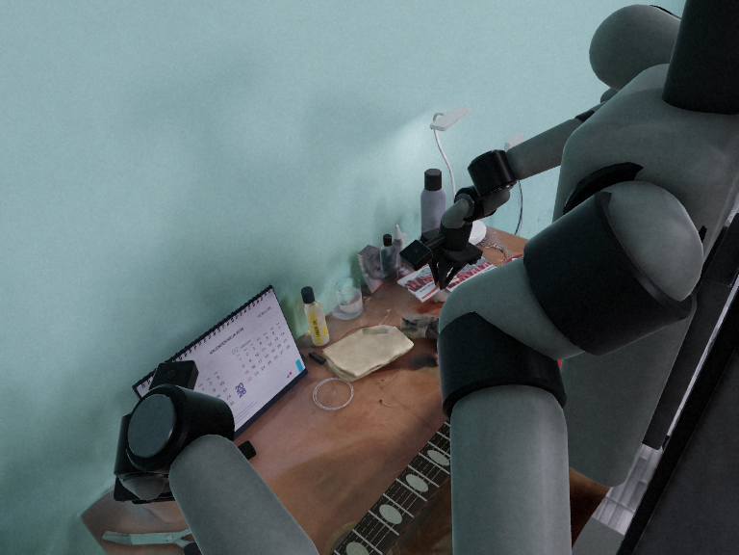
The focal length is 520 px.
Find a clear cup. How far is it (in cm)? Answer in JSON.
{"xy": [344, 290], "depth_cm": 105.9}
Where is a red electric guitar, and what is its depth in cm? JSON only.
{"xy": [369, 529], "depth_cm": 60.5}
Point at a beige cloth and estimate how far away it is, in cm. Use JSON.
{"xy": [349, 364], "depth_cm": 92.0}
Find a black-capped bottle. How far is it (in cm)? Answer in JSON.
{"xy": [391, 272], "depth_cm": 109.1}
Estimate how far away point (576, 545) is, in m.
1.075
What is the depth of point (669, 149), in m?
0.349
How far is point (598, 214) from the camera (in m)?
0.315
